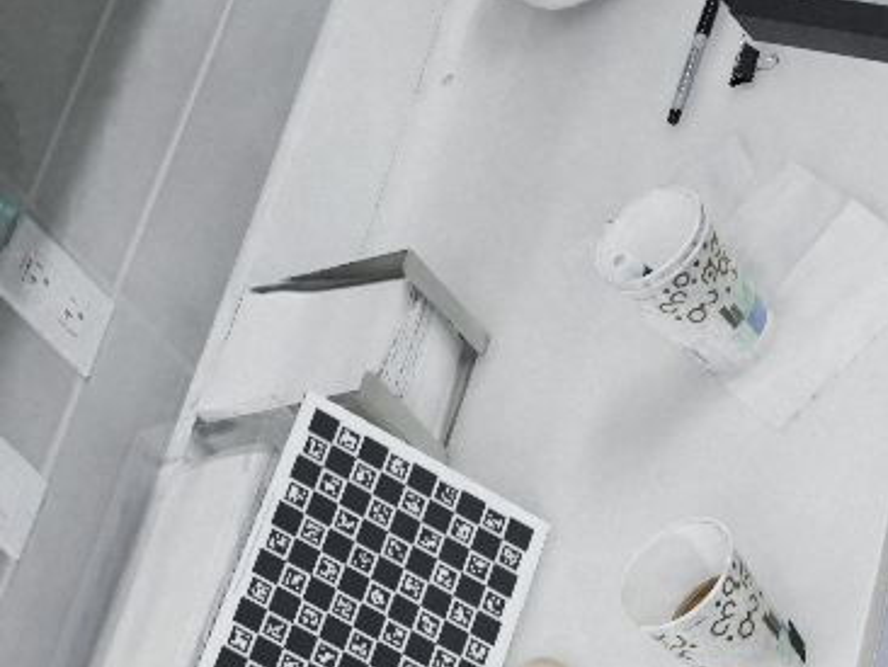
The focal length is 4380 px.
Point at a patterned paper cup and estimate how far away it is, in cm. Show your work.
Position in the image: (682, 602)
Edges: (676, 657), (756, 577)
Size in pixels = sqrt((756 - 676)^2 + (657 - 577)^2) = 113 px
True size: about 7.4 cm
Distance = focal length * true size / size in pixels = 4380 * 7.4 / 113 = 286.8 cm
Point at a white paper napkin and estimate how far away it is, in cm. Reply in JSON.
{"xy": [860, 255], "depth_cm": 317.4}
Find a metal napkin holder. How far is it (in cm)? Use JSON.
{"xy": [450, 306], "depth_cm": 333.1}
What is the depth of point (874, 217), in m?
3.187
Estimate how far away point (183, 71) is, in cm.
344.5
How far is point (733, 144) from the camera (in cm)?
335.9
